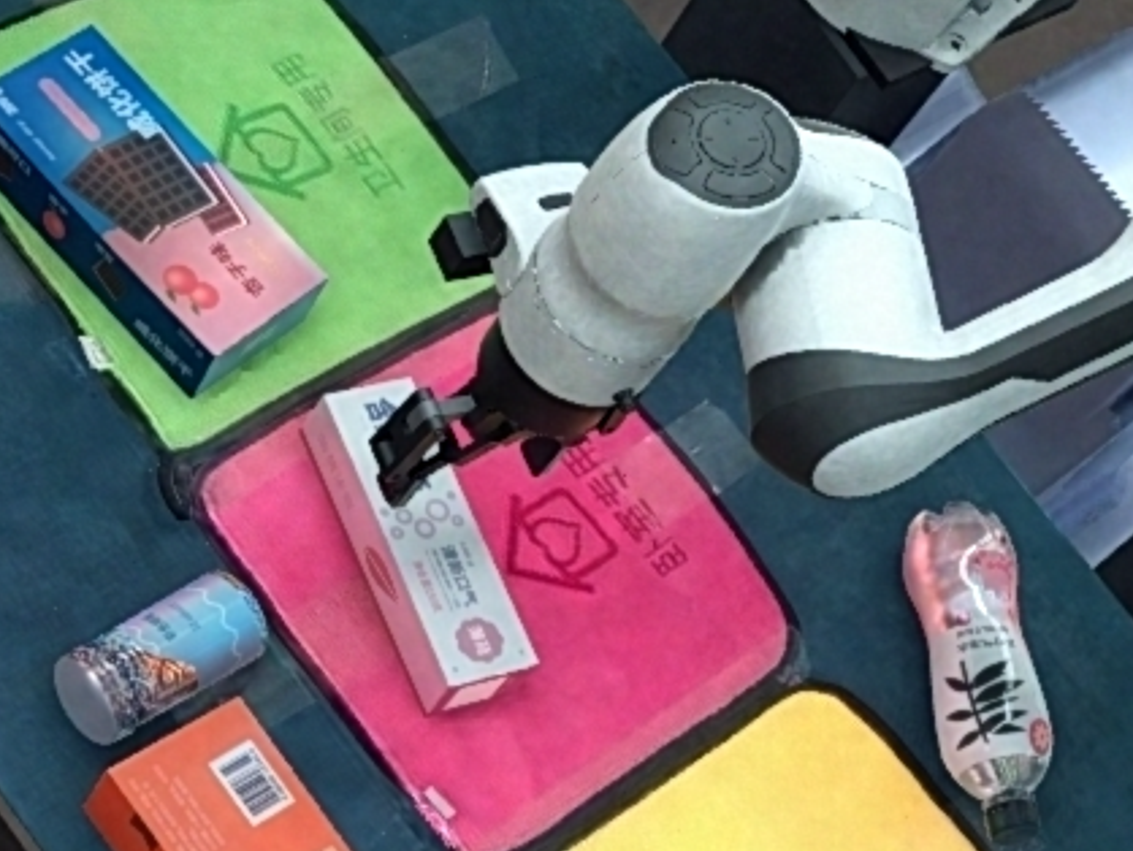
**Question:** How wide is the drink bottle at <985, 668>, so I know how far to open the claw in m?
**Answer:** About 0.06 meters.

**Question:** How far does the drink bottle at <985, 668> extend at its longest in m?
**Answer:** 0.19 meters or so.

**Question:** How far into the scene is the drink bottle at <985, 668>, counting from the camera in m?
**Answer:** 1.73 meters from the camera.

**Question:** How far into the scene is the orange snack box at <193, 833>, counting from the camera in m?
**Answer:** 1.51 meters from the camera.

**Question:** the depth at the green cloth at <242, 39> in m?
**Answer:** That's 1.82 meters.

